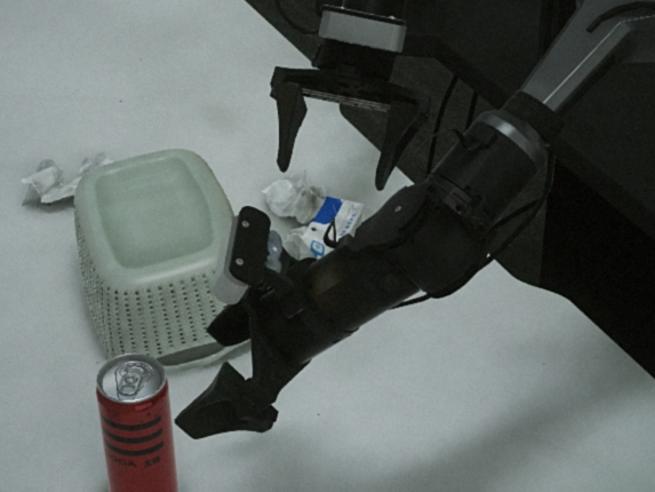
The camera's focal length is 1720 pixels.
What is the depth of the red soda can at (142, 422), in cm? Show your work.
Actual span ~ 5.6 cm
Endpoints: (100, 427), (172, 420)
Span in the image = sqrt((172 - 100)**2 + (427 - 420)**2) = 72 px
Depth = focal length * actual span / span in the image = 1720 * 5.6 / 72 = 133.8 cm
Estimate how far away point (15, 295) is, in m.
1.632
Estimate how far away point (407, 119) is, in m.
1.513
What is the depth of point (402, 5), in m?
1.569
